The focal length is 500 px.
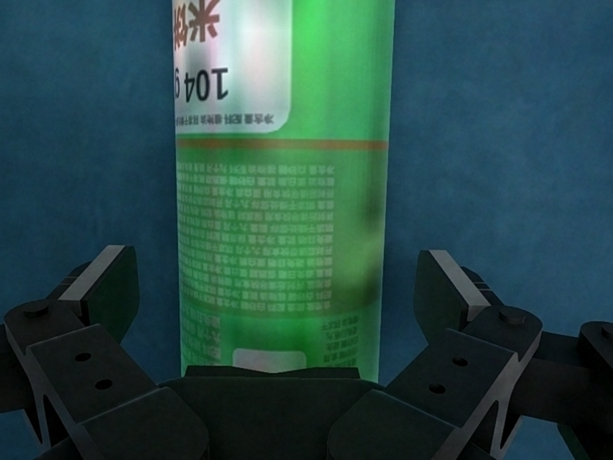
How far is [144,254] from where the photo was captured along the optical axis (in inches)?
7.55

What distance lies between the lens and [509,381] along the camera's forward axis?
88 mm

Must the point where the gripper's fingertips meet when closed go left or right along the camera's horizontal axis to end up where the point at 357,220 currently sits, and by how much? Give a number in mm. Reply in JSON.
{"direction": "right", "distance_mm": 23}

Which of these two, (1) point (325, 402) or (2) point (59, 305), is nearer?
(1) point (325, 402)

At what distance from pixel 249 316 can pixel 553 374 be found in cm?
7.1

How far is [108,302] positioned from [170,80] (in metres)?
0.094

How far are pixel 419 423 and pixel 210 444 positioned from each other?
29 mm

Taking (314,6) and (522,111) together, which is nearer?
(314,6)

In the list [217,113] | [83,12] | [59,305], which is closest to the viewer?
[59,305]

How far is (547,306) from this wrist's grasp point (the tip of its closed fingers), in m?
0.117

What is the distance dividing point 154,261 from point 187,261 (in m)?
0.058

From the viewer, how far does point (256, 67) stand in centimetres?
12.0

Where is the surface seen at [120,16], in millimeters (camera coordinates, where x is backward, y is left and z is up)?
(-177, 67, 77)

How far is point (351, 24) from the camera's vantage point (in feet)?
0.405

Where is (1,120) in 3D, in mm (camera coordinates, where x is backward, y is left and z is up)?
(-181, 114, 41)

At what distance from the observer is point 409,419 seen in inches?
2.55

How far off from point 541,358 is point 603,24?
0.144m

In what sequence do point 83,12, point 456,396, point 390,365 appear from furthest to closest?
point 390,365 → point 83,12 → point 456,396

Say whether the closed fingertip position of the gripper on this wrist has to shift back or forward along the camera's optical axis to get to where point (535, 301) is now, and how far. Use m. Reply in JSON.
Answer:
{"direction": "forward", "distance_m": 0.047}

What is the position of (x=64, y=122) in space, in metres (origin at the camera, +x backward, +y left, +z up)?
(-0.182, 0.091, 0.040)

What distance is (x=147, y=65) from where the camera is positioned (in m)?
0.180

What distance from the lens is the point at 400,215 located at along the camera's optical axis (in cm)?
19.4

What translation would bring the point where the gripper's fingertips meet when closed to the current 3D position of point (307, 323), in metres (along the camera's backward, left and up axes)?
(0.023, -0.009, -0.012)

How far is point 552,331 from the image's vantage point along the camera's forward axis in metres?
0.204

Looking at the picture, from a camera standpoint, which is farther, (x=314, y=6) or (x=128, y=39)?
(x=128, y=39)

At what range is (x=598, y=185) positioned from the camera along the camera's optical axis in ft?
0.641

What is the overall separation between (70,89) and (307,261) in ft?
0.388
